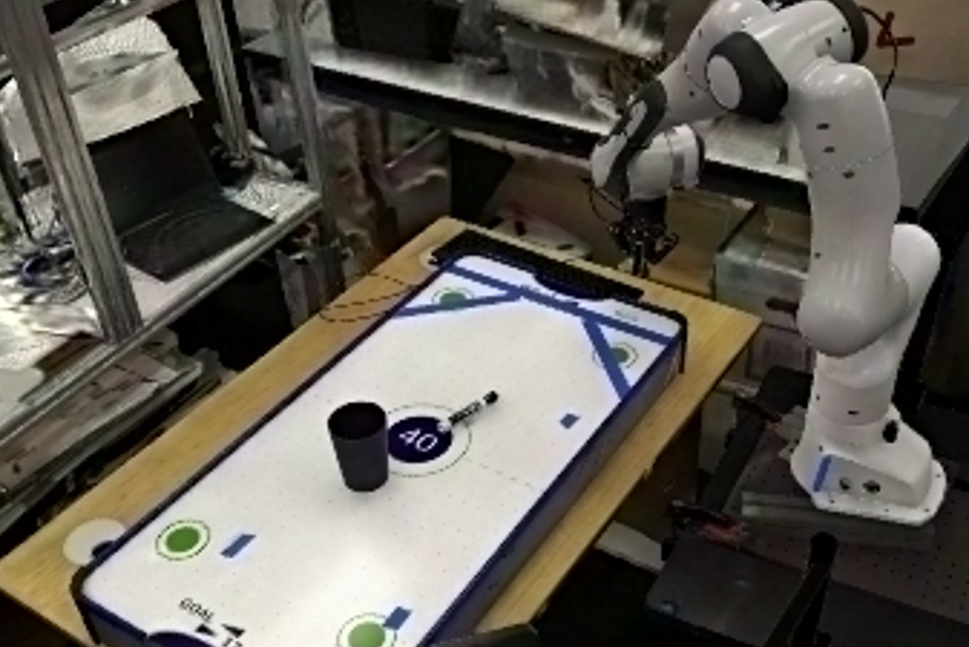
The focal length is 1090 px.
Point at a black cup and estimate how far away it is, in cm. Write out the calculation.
Location: (360, 435)
Edges: (357, 403), (357, 491)
Size in pixels = 491 - 403 = 88 px
Actual size ≈ 13.3 cm
Depth = focal length · actual size / size in pixels = 1090 · 13.3 / 88 = 164.7 cm
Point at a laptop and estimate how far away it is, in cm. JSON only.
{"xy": [205, 219], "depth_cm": 248.2}
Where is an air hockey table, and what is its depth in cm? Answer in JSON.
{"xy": [306, 590], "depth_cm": 152.2}
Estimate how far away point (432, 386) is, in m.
1.855
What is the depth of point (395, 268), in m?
2.296
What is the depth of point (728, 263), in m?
2.408
